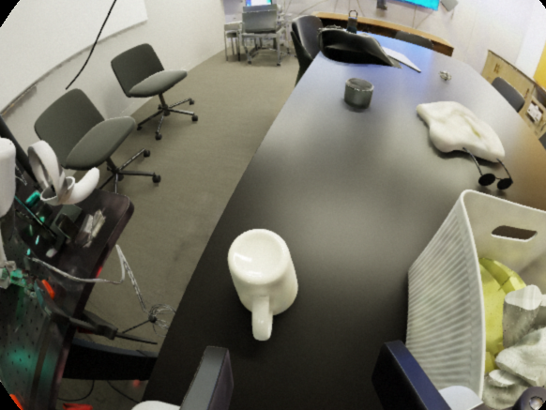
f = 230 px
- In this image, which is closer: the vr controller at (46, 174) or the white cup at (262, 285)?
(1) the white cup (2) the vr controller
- 1
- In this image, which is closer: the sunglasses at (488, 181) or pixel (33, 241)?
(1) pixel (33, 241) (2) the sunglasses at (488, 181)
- 1
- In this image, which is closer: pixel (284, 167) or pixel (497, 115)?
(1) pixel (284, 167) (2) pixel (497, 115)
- 1
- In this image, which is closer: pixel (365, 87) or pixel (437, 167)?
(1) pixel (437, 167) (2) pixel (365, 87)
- 1
